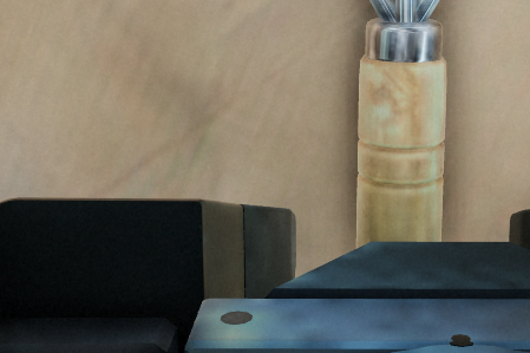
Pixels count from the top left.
Taken left-right from the claw, the spot at pixel (503, 86) is located 21 mm right.
The side-to-side move that centers the gripper on the spot at pixel (265, 46) is 28 mm left.
The approach depth from the fingertips to the spot at pixel (503, 86) is about 13 mm.
